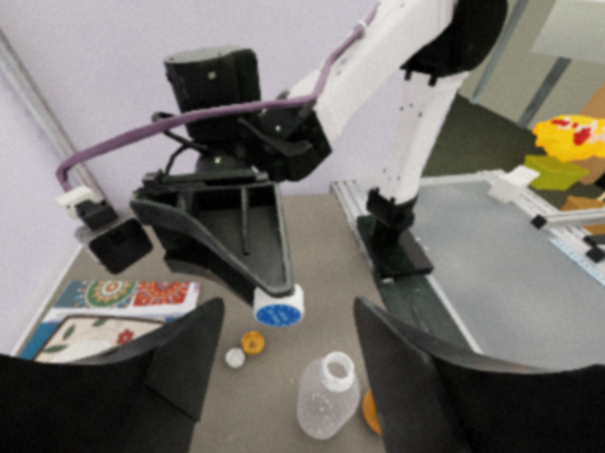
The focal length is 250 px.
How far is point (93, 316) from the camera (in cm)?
47.9
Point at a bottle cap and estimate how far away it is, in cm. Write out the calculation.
Location: (267, 308)
Opposite edges: (254, 305), (302, 305)
Size in the image = 302 − 254 = 48 px
Real size ≈ 2.7 cm
Distance = focal length × real size / size in the image = 250 × 2.7 / 48 = 14.1 cm
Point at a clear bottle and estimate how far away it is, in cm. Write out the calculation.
Location: (337, 404)
Opposite edges: (298, 395), (359, 395)
Size in the image = 359 − 298 = 61 px
Real size ≈ 6.3 cm
Distance = focal length × real size / size in the image = 250 × 6.3 / 61 = 25.8 cm
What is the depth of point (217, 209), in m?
0.18
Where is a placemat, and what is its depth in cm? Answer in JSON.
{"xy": [163, 294], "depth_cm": 53.3}
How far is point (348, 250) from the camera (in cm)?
61.4
